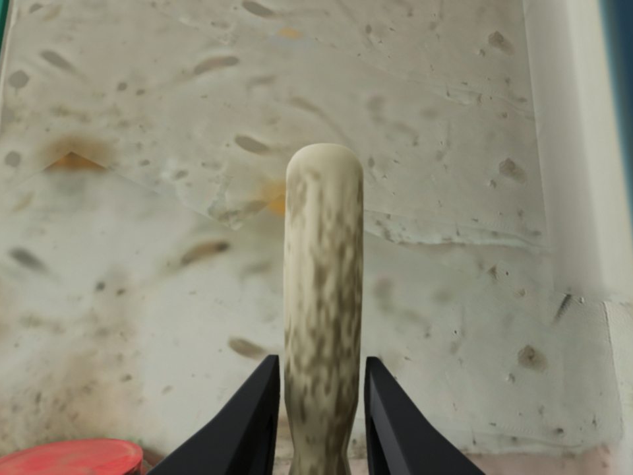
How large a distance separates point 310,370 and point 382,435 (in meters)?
0.022

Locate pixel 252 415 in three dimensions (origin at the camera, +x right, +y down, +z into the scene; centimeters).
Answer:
(-1.2, 3.4, 7.2)

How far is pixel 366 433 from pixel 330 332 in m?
0.030

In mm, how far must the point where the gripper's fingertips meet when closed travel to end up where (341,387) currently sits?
16

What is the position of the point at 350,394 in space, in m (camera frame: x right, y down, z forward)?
(0.008, 0.038, 0.092)

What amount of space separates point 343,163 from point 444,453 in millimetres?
69

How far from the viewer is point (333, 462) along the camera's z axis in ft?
0.292

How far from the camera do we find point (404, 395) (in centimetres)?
8.0

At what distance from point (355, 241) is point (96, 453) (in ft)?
1.148

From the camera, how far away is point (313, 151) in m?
0.102

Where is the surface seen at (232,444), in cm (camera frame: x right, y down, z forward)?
(-1.4, 3.4, 6.2)

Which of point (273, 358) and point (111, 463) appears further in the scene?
point (111, 463)

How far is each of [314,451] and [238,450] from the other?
34 mm

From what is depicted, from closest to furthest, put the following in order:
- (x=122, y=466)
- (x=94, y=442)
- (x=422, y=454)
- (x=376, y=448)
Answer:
(x=422, y=454), (x=376, y=448), (x=122, y=466), (x=94, y=442)

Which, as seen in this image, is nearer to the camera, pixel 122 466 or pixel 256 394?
pixel 256 394

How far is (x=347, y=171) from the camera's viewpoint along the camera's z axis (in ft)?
0.334

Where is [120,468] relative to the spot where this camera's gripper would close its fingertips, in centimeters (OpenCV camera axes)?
(-15.4, 14.1, 18.7)

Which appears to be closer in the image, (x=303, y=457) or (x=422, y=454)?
(x=422, y=454)

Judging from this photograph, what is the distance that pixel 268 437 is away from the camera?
91 millimetres

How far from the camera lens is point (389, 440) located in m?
0.070

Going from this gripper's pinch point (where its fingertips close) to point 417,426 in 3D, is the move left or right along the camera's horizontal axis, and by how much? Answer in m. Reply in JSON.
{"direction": "right", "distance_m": 0.017}

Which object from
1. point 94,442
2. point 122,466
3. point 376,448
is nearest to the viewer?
point 376,448

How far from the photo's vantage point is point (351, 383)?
9.2 cm

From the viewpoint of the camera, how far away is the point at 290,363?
9.4cm

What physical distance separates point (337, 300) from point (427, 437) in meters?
0.037

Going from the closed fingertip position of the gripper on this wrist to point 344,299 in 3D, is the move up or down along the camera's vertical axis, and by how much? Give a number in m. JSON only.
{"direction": "up", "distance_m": 0.022}

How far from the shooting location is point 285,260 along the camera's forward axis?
0.334 ft
